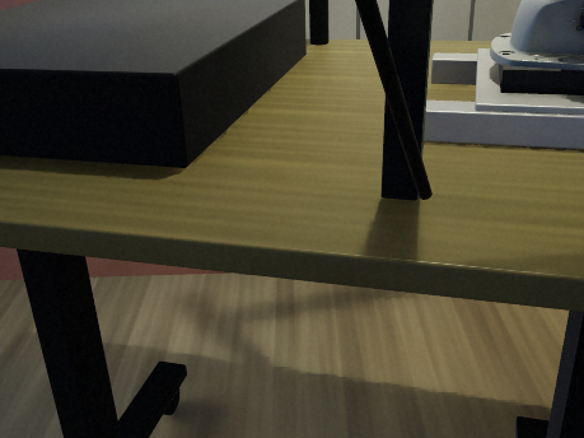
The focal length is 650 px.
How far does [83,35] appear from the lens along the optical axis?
0.76 meters

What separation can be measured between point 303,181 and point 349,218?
0.08 meters

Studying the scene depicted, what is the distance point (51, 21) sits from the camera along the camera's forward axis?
0.86 m

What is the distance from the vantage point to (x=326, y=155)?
631 millimetres

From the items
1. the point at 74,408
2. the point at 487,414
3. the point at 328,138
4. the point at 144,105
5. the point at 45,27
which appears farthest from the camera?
the point at 487,414

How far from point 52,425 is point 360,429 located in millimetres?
704

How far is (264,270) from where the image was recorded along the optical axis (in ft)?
1.58

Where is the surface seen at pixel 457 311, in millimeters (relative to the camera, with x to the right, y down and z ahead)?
(466, 260, 1856)

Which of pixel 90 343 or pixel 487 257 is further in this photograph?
pixel 90 343

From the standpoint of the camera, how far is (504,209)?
0.51 meters

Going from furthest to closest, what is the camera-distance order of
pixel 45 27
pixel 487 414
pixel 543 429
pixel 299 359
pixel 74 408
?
pixel 299 359
pixel 487 414
pixel 543 429
pixel 74 408
pixel 45 27

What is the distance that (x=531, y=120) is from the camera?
2.038 ft

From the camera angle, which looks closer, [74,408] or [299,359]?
[74,408]

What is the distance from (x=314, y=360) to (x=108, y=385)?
639 millimetres

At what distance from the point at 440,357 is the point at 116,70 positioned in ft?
4.28

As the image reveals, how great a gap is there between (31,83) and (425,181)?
51.1 cm

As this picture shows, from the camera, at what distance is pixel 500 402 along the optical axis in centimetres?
152.4

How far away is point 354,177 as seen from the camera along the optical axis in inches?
22.86

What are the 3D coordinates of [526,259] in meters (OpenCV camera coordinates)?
(0.158, 0.027, 0.445)

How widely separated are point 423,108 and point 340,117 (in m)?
0.24

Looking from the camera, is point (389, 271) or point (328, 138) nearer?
point (389, 271)

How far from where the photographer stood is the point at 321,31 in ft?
3.54

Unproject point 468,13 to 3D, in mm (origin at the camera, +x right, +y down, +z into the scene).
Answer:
(464, -539, 1726)
